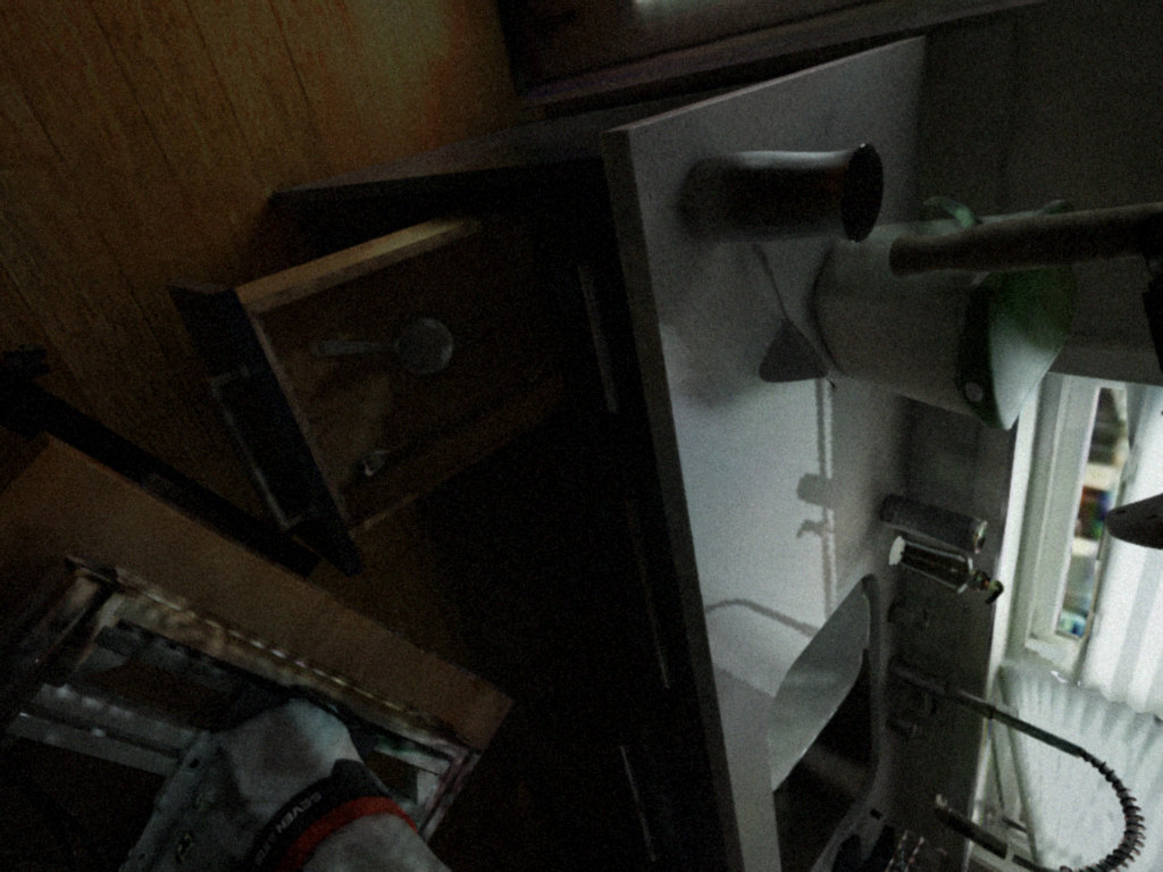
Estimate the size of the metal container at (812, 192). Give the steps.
Physical size ≈ 17.5 cm
Opposite edges: (682, 195), (882, 193)
Apparent size = √((882 − 682)² + (195 − 193)²) = 200 px
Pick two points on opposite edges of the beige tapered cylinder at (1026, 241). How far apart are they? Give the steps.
Physical size ≈ 3.8 cm
Opposite edges: (1024, 218), (1030, 269)
Apparent size = √((1030 − 1024)² + (269 − 218)²) = 51 px
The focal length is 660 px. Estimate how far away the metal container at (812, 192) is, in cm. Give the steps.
Depth = focal length × physical size ÷ apparent size = 660 × 17.5 ÷ 200 = 57.8 cm
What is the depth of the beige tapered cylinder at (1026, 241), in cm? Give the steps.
Depth = focal length × physical size ÷ apparent size = 660 × 3.8 ÷ 51 = 49.2 cm
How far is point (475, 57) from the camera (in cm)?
144.5
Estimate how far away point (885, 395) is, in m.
1.088
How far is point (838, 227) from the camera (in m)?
0.547
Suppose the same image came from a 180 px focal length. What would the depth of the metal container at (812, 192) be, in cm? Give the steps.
Depth = focal length × physical size ÷ apparent size = 180 × 17.5 ÷ 200 = 15.8 cm
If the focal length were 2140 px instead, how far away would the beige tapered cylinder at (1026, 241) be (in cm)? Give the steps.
Depth = focal length × physical size ÷ apparent size = 2140 × 3.8 ÷ 51 = 159.5 cm
